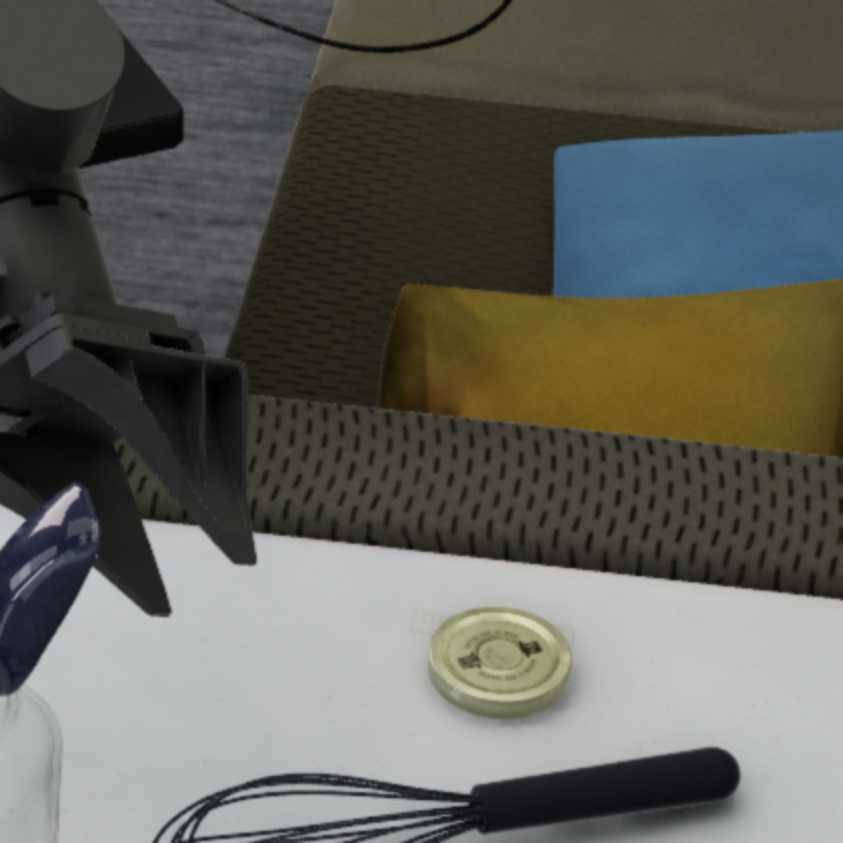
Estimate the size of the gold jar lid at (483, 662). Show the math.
True size: about 6.6 cm
Edges: (427, 662), (572, 662)
Size in the image = 572 - 427 = 145 px
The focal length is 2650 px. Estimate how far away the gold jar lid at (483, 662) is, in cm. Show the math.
Depth = focal length * true size / size in the image = 2650 * 6.6 / 145 = 120.6 cm
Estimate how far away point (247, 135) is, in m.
2.882
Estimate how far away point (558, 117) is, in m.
2.040
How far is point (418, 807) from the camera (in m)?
1.147
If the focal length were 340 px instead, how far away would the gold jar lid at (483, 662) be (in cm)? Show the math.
Depth = focal length * true size / size in the image = 340 * 6.6 / 145 = 15.5 cm
